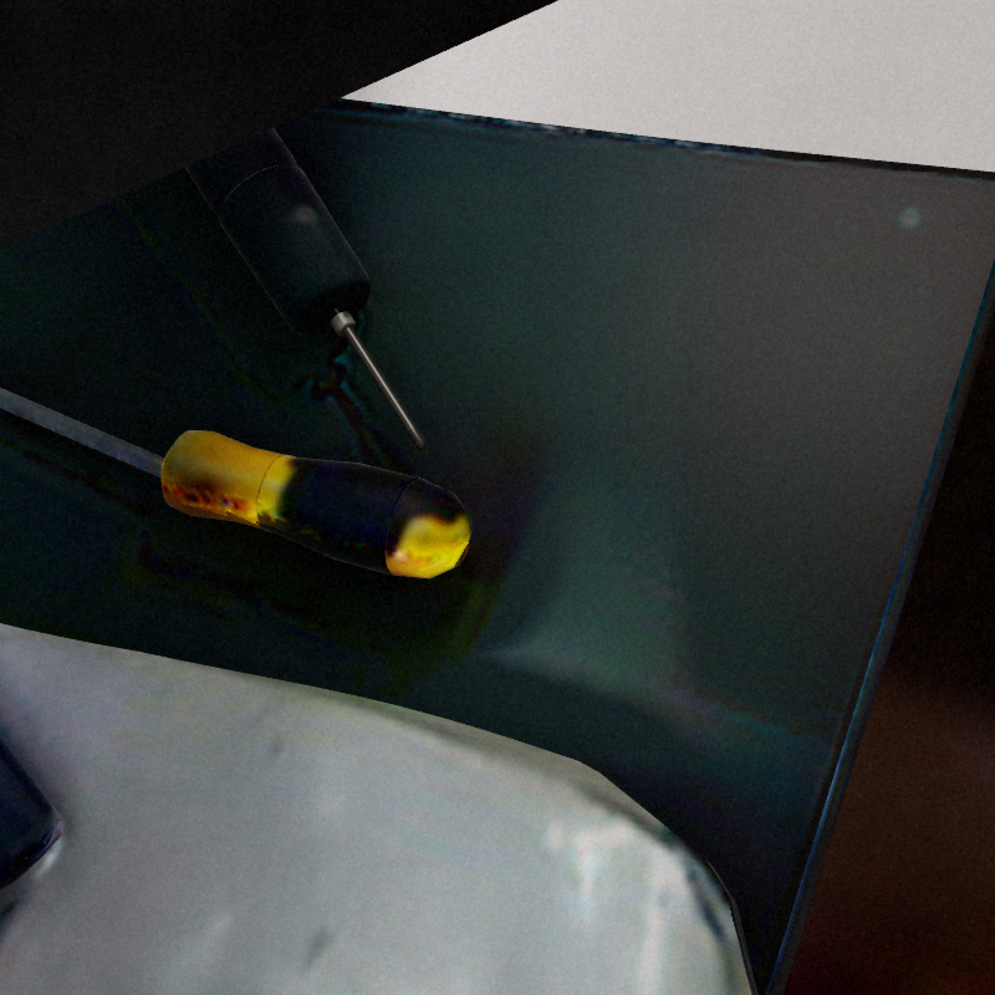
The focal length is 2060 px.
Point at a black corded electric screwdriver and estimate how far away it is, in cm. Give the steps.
Pixel: (295, 223)
Opposite edges: (287, 323), (363, 268)
Span in pixels = sqrt((363 - 287)^2 + (323 - 268)^2) = 94 px
Actual span: about 2.9 cm
Distance = focal length * actual span / span in pixels = 2060 * 2.9 / 94 = 63.6 cm
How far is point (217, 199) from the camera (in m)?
0.65
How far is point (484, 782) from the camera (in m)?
0.57
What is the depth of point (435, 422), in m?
0.64
